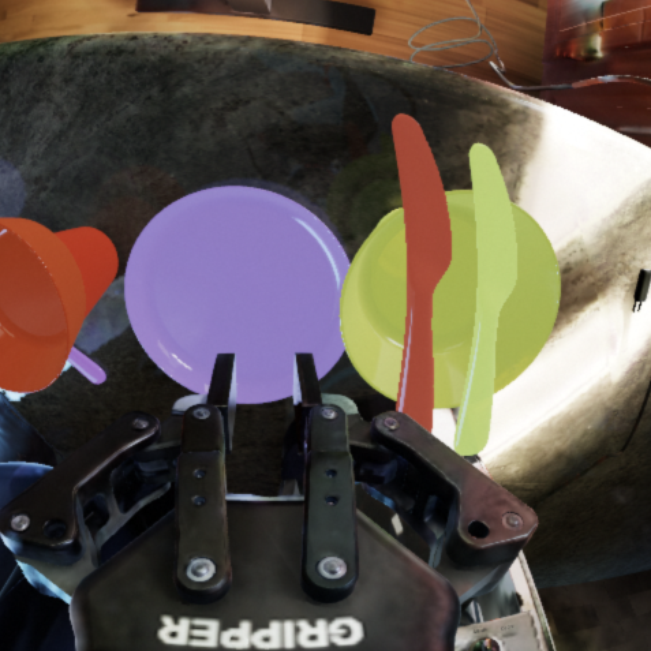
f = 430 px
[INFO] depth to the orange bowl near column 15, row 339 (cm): 25.7
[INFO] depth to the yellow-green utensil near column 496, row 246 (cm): 19.1
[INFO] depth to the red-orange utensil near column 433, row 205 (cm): 18.3
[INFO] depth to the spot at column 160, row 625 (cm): 6.4
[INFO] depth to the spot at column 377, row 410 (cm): 37.8
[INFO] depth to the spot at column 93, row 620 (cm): 6.1
